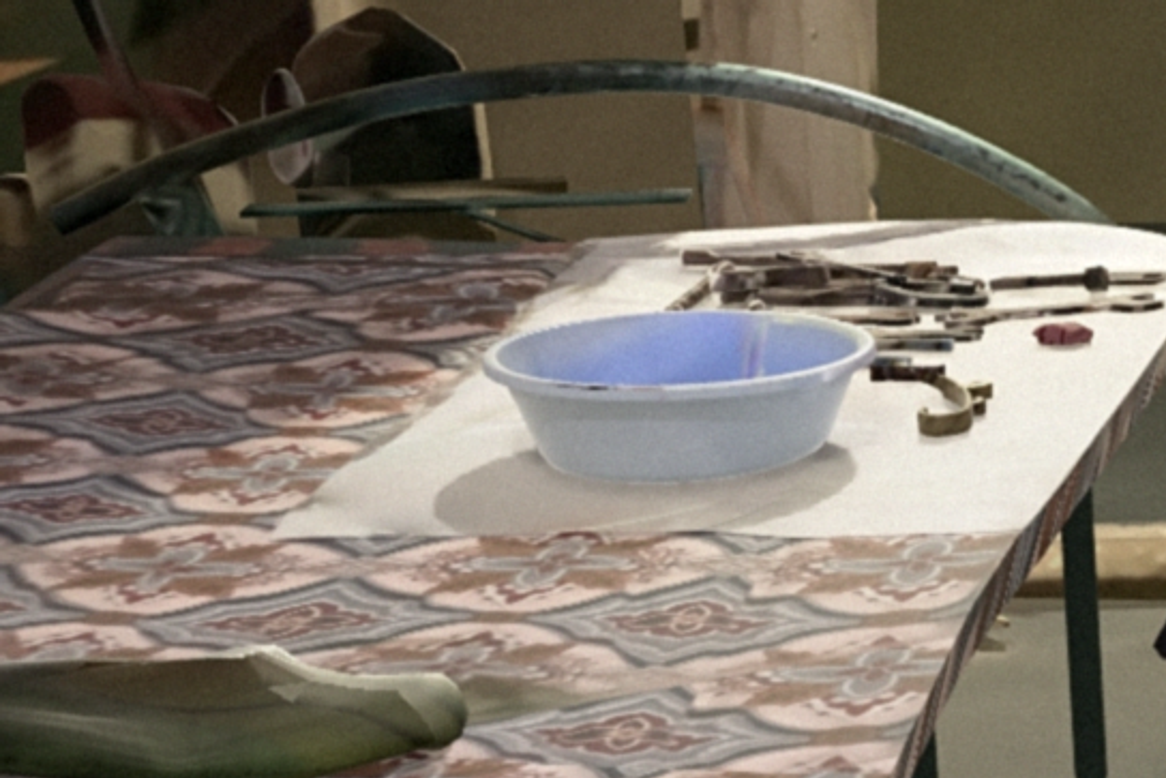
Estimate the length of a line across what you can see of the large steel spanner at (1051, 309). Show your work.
Physical size ≈ 20.6 cm
Opposite edges: (934, 320), (1165, 300)
Size in pixels = √((1165 − 934)² + (320 − 300)²) = 232 px
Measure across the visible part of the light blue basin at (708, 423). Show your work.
Physical size ≈ 26.6 cm
Opposite edges: (512, 397), (843, 397)
Size in pixels = 843 − 512 = 331 px
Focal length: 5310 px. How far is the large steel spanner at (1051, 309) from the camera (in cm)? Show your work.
Distance = focal length × physical size ÷ size in pixels = 5310 × 20.6 ÷ 232 = 471.5 cm
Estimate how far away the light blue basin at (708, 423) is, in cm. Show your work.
Distance = focal length × physical size ÷ size in pixels = 5310 × 26.6 ÷ 331 = 426.7 cm
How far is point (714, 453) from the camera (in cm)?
421.7
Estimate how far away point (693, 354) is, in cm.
446.1
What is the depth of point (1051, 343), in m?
4.60
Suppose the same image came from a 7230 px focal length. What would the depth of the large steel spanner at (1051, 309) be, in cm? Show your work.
Distance = focal length × physical size ÷ size in pixels = 7230 × 20.6 ÷ 232 = 642.0 cm
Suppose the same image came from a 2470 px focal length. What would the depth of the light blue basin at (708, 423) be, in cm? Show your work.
Distance = focal length × physical size ÷ size in pixels = 2470 × 26.6 ÷ 331 = 198.5 cm
